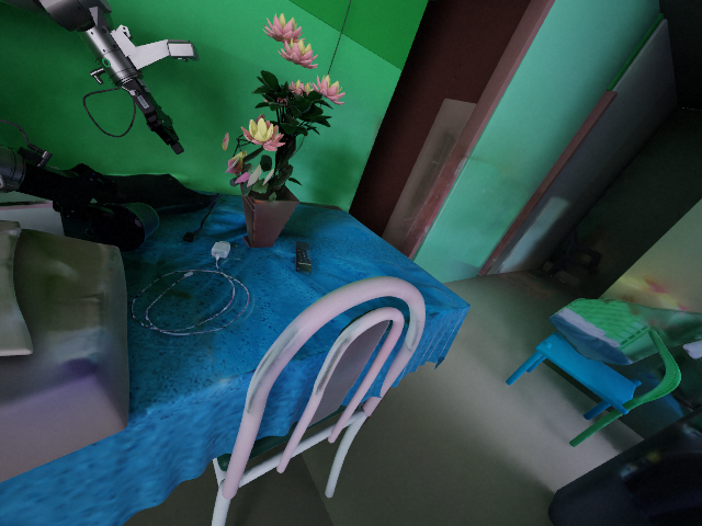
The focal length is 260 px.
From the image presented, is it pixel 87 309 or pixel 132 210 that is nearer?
pixel 87 309

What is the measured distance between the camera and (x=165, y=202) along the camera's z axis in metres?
0.650

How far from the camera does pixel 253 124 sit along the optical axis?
1.601 feet

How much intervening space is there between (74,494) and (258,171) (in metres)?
0.532

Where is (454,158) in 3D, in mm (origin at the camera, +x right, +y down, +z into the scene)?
(662, -696, 1816)

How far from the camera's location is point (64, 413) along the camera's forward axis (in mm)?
212

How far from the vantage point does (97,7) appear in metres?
0.395

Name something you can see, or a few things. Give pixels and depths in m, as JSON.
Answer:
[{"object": "flower planter", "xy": [259, 204], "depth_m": 0.596}, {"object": "black remote control", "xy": [299, 262], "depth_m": 0.674}]

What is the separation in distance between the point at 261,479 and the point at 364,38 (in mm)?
1619

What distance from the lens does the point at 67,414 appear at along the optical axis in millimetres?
215

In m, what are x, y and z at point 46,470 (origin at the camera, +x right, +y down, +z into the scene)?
(-0.323, 0.219, 0.241)

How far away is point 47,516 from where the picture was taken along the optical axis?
0.265 meters

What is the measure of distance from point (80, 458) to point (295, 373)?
277 mm

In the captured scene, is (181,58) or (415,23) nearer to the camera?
(181,58)

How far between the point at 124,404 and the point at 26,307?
0.483 feet

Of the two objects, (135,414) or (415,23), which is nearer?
(135,414)

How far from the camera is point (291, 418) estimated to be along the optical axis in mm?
508

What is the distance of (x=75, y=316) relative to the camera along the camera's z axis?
0.261 m
